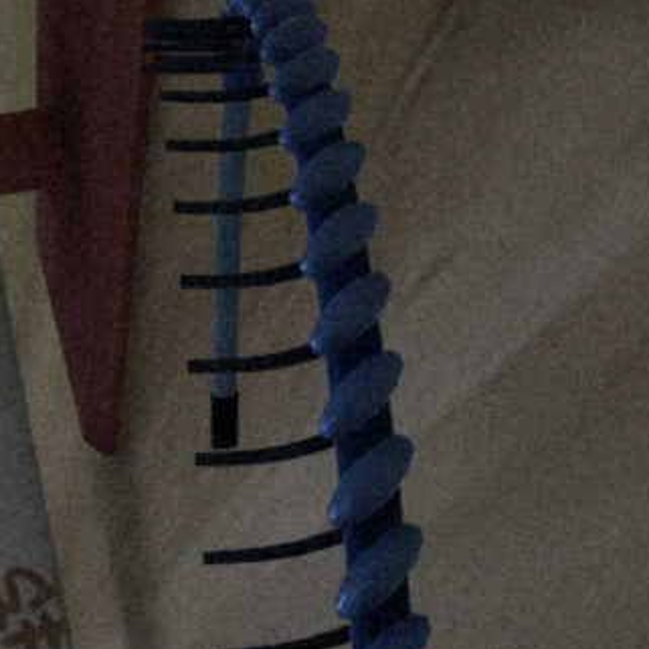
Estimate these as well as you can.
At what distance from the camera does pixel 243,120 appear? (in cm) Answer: 19.8
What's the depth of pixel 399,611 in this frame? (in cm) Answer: 10.9
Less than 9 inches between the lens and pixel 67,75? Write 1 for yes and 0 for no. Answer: 0
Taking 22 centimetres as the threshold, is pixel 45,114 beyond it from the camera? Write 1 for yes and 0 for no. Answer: 1
